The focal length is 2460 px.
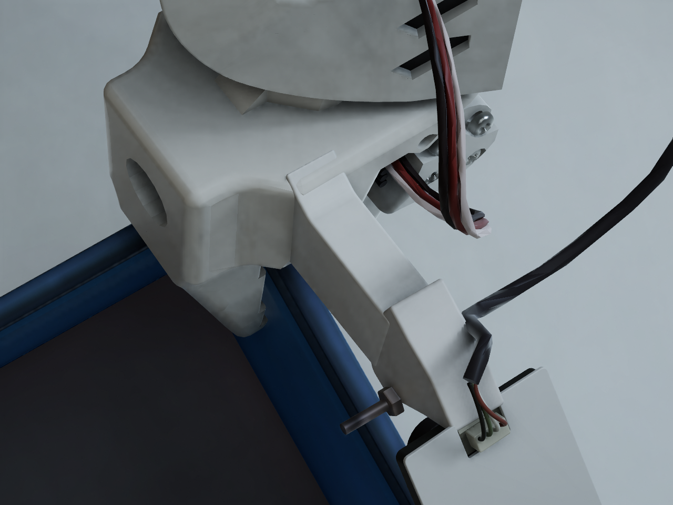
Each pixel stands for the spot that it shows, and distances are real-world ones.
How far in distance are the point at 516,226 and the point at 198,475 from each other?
13.4cm

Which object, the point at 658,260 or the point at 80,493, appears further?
the point at 658,260

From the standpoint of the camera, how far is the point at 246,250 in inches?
18.34

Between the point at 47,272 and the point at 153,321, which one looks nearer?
the point at 47,272

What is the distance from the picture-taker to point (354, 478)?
53.5 cm

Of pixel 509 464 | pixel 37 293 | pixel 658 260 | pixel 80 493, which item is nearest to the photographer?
pixel 509 464

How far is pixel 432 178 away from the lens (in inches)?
18.68

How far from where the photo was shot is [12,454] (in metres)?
0.549

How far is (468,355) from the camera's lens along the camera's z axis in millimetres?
433

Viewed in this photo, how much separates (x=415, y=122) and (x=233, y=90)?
0.034 m

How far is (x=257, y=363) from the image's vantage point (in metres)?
0.556

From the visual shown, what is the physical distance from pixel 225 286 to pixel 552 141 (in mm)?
188

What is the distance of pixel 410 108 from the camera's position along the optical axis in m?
0.454

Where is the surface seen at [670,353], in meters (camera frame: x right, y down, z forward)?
(0.086, 0.026, 0.632)

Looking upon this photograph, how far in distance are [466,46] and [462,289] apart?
0.676 ft

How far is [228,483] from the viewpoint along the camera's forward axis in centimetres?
55.7

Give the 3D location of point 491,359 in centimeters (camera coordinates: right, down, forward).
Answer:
(4.0, 2.7, 62.9)

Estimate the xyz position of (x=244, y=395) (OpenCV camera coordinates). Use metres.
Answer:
(-0.021, 0.033, 0.560)

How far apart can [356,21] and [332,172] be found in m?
0.036

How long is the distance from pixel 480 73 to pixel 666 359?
204mm

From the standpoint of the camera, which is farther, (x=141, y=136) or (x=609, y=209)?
(x=609, y=209)

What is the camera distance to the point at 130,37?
26.36 inches

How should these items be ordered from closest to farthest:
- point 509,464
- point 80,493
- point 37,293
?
point 509,464
point 37,293
point 80,493
